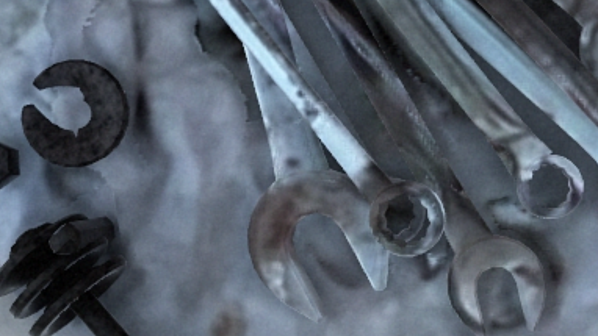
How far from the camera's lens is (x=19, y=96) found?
25.8 centimetres

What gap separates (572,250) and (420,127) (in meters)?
0.056

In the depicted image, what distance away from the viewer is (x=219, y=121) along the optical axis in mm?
259

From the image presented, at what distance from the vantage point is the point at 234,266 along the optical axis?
25.5 cm

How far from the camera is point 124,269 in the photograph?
0.251m

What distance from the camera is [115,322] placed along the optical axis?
0.242 metres

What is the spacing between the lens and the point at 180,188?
25.8 centimetres

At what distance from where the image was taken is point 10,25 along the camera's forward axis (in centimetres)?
26.4

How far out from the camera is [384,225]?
235 millimetres

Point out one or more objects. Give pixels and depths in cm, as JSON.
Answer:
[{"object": "dark bolt", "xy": [74, 246], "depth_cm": 22.8}]

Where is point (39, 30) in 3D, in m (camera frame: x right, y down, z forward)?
(-0.079, -0.042, 0.264)

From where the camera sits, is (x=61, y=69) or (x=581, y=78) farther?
(x=61, y=69)

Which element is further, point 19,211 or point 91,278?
point 19,211

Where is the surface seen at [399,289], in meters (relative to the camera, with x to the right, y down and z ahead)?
(0.029, 0.035, 0.251)

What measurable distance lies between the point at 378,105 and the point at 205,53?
0.054 meters

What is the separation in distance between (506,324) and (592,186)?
0.047 meters
